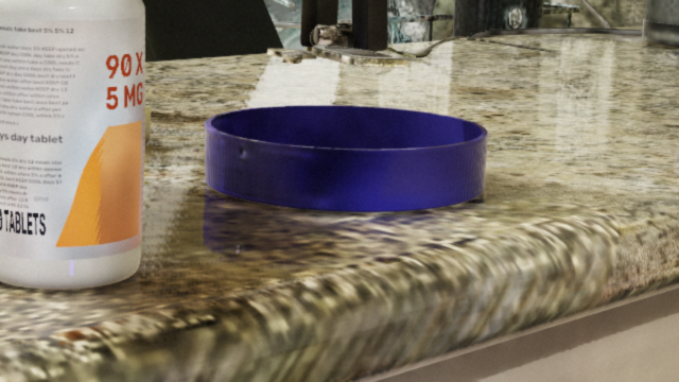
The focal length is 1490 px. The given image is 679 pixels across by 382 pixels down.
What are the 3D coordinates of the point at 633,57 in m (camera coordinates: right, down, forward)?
(0.223, -0.101, 1.125)

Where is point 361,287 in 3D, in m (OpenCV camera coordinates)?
(0.007, 0.030, 0.457)

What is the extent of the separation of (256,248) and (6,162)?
0.098 meters

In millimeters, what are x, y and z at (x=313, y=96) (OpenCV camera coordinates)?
(-15, -55, 859)

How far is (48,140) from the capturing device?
0.419 meters

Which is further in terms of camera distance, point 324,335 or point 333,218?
point 333,218

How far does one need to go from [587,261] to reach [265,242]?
0.118m

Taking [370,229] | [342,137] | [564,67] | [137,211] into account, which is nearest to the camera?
[137,211]

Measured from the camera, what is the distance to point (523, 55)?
3.658 ft

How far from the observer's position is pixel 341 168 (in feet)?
1.785

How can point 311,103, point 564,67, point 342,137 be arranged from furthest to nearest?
point 564,67, point 311,103, point 342,137

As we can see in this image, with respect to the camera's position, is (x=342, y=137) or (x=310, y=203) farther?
(x=342, y=137)

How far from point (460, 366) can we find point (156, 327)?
0.487ft

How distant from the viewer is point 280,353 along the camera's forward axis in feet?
1.390

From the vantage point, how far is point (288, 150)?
1.794 ft

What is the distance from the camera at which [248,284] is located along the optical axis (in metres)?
0.445

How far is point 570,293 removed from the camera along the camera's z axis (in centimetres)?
52.4

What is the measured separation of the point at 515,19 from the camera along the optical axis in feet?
4.333

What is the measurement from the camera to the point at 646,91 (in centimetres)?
92.7

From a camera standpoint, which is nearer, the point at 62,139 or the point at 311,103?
the point at 62,139

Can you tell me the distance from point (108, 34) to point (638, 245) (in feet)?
0.758

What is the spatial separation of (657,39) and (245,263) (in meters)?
0.808

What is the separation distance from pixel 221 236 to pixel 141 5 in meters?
0.102
